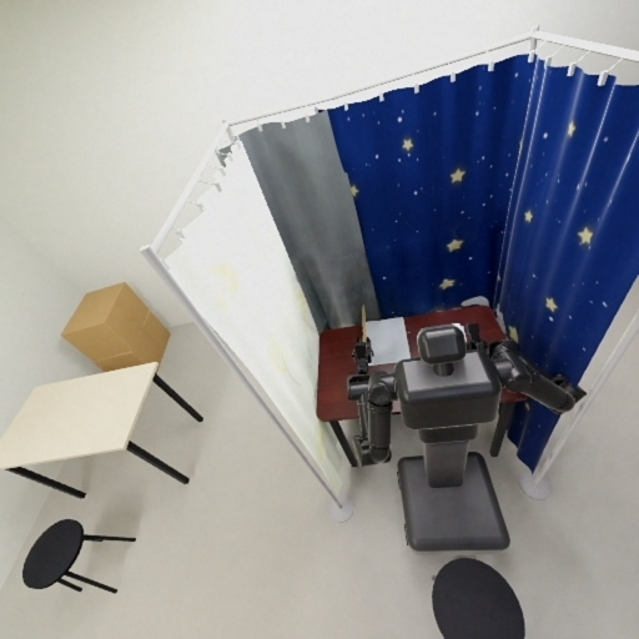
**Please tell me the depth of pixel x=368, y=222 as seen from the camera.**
152cm

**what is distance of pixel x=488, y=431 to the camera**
210cm

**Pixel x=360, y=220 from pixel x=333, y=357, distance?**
78cm

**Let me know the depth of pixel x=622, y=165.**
80cm

